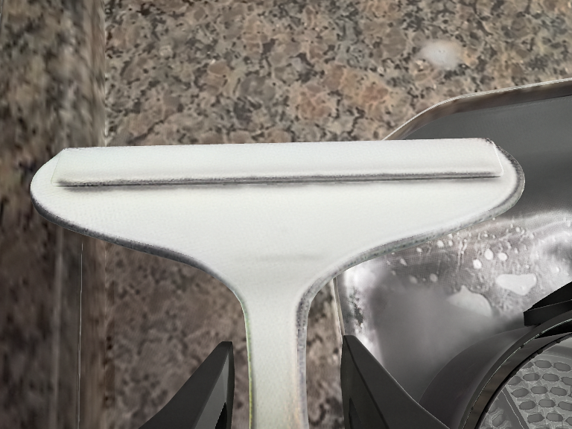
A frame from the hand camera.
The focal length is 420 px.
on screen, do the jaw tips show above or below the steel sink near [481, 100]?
The jaw tips appear below the steel sink near [481, 100] in the 2D image.
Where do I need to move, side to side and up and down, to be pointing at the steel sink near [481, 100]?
Move the gripper 101 millimetres to the right and 41 millimetres up.
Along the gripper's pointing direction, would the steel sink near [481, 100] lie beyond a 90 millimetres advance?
yes
